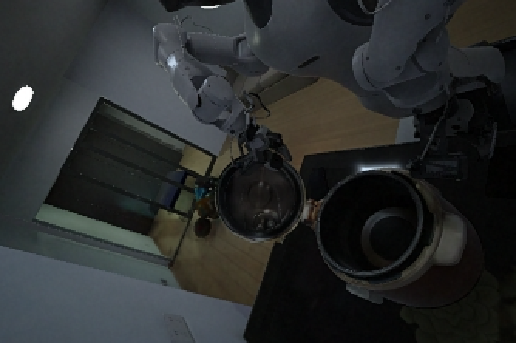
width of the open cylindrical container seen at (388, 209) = 23 cm
